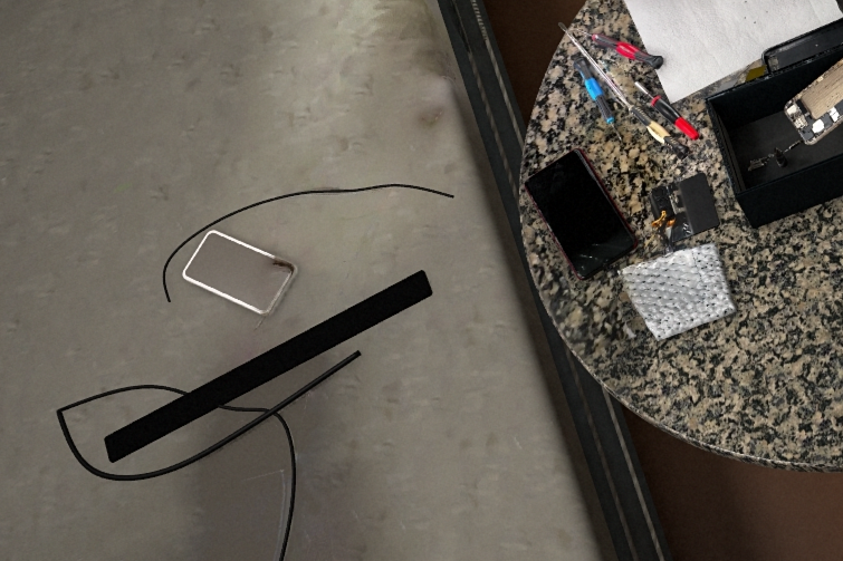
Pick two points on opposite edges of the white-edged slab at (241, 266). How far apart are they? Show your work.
Physical size ≈ 7.8 cm
Opposite edges: (227, 298), (251, 246)
Size in pixels = √((251 - 227)² + (298 - 246)²) = 57 px
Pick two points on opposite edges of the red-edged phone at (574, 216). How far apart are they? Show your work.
Physical size ≈ 7.9 cm
Opposite edges: (550, 232), (610, 195)
Size in pixels = √((610 - 550)² + (232 - 195)²) = 70 px
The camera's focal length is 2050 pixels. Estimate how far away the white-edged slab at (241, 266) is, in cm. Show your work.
Depth = focal length · physical size / size in pixels = 2050 · 7.8 / 57 = 280.5 cm
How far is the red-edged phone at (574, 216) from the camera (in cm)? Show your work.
Depth = focal length · physical size / size in pixels = 2050 · 7.9 / 70 = 231.4 cm
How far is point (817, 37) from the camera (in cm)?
230.7
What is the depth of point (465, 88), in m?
2.851
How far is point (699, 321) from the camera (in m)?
2.189
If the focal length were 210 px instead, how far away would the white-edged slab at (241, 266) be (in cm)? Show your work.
Depth = focal length · physical size / size in pixels = 210 · 7.8 / 57 = 28.7 cm
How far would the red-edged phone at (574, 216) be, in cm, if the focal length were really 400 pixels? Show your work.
Depth = focal length · physical size / size in pixels = 400 · 7.9 / 70 = 45.1 cm
